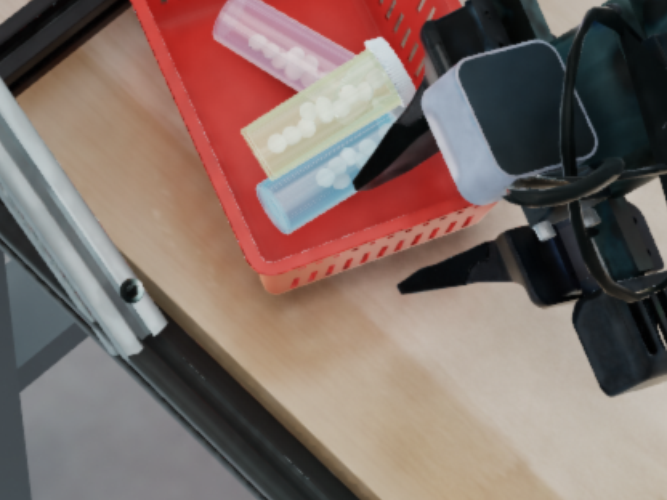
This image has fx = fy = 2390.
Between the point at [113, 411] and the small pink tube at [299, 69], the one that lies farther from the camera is the point at [113, 411].
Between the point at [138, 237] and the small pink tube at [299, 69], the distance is 9 centimetres.
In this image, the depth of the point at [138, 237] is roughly 90 centimetres.
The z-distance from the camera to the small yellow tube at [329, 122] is 88 centimetres.
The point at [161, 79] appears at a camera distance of 93 centimetres.
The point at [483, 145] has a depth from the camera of 73 centimetres.
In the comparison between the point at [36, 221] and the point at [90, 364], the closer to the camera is the point at [36, 221].
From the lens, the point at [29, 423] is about 174 centimetres away.
